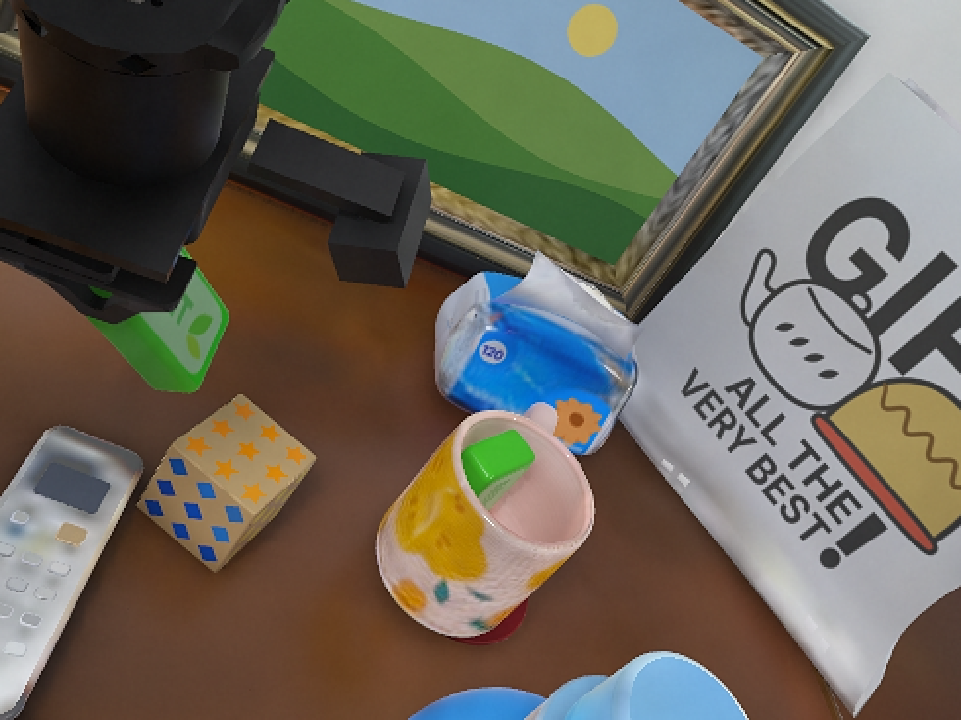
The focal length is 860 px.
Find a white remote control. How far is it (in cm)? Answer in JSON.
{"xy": [73, 497], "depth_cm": 41.1}
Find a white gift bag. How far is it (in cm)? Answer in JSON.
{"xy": [938, 307], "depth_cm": 60.5}
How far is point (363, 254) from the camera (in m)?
0.29
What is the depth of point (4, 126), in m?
0.26
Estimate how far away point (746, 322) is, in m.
0.69
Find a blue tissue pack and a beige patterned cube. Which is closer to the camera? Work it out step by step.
Blue tissue pack: at (550, 340), depth: about 63.6 cm
Beige patterned cube: at (238, 489), depth: about 42.2 cm
Depths: 42.2 < 63.6
Closer to the camera: beige patterned cube
